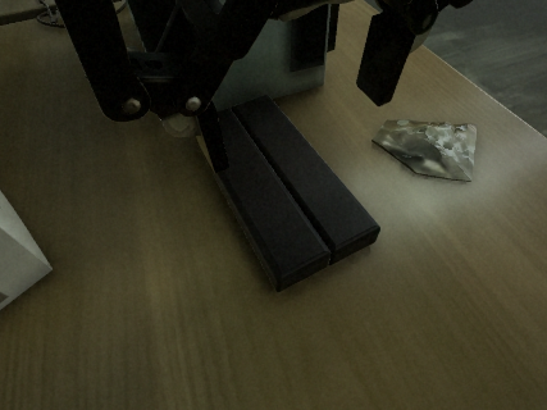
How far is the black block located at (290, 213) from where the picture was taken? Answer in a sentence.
From the look of it, the black block located at (290, 213) is 187 millimetres from the camera.
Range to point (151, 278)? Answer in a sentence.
Point (151, 278) appears at a camera distance of 185 millimetres.
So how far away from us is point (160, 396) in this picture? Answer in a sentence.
From the viewpoint of this photo, point (160, 396) is 150 millimetres away.
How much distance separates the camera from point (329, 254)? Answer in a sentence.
In this image, the depth of point (329, 254) is roughly 171 millimetres.
